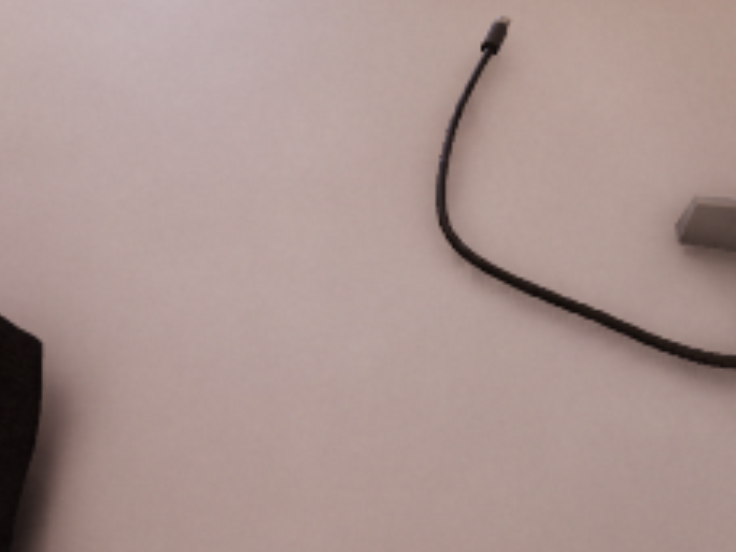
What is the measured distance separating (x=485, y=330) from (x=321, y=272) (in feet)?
0.187

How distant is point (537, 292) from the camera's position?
20.9cm

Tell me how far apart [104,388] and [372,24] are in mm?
198

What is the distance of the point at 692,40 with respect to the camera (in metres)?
0.295

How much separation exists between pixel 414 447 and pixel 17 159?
0.606ft

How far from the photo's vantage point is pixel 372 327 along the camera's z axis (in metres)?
0.206

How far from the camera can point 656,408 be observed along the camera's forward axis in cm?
18.8

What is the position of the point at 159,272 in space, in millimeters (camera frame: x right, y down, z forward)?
(-69, 0, 220)

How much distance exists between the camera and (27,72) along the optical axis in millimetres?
285

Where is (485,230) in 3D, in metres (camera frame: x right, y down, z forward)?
(0.041, -0.014, 0.230)

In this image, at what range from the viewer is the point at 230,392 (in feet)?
0.632

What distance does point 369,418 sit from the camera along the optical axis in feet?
0.614

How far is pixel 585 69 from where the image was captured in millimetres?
283

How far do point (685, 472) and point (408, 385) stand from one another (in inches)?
3.14

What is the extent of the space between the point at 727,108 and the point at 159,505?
0.254 metres

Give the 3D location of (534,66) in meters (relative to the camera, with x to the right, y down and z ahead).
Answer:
(0.069, -0.086, 0.285)

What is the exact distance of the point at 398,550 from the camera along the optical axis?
164mm

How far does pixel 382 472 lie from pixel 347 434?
0.015 m
